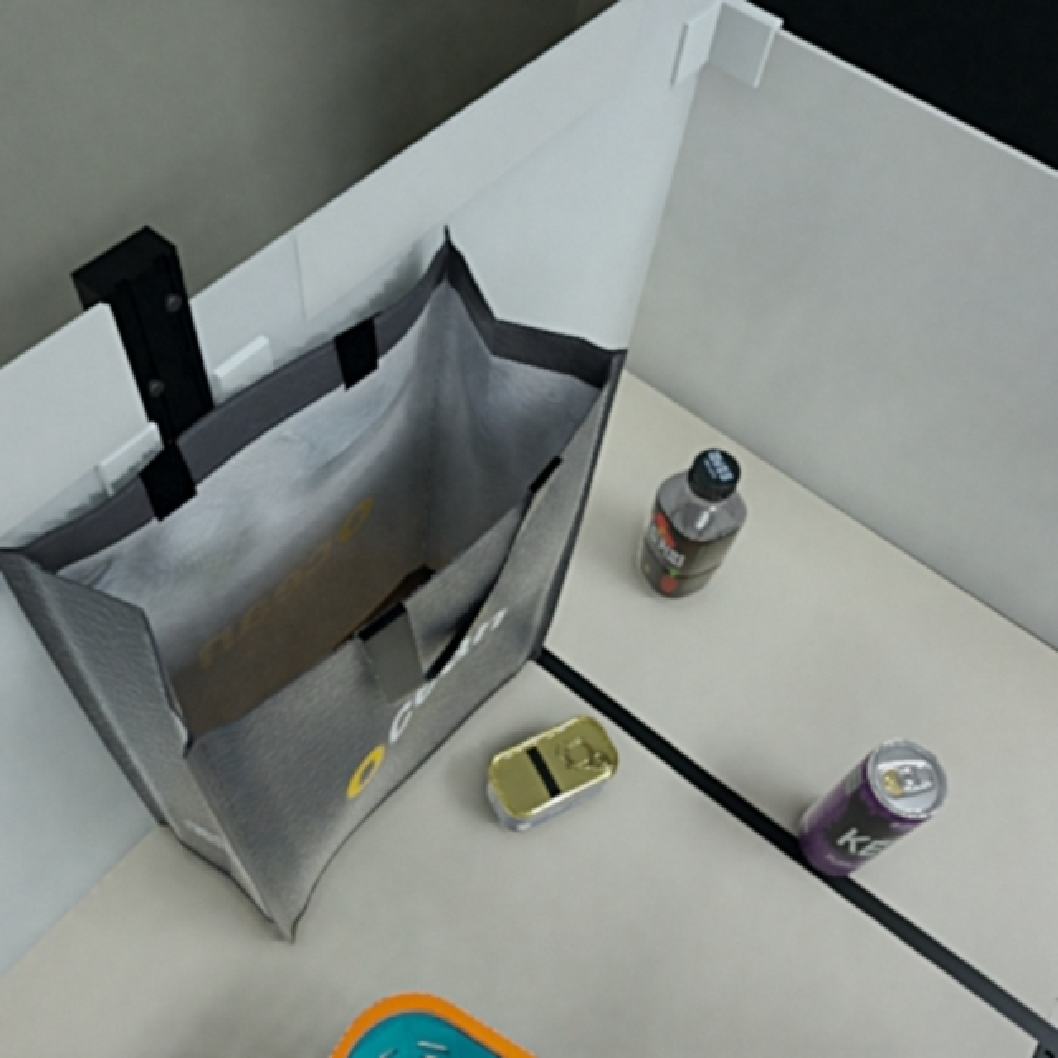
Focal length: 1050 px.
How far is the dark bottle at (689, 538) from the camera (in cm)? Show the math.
Real span ≈ 7.4 cm
Endpoints: (646, 519), (727, 556)
Span in pixels = √((727 - 646)² + (556 - 519)²) = 89 px
Distance from the camera = focal length × real span / span in pixels = 1050 × 7.4 / 89 = 87.3 cm
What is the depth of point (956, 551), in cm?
94.9
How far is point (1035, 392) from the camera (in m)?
0.790
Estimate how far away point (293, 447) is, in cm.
56.0
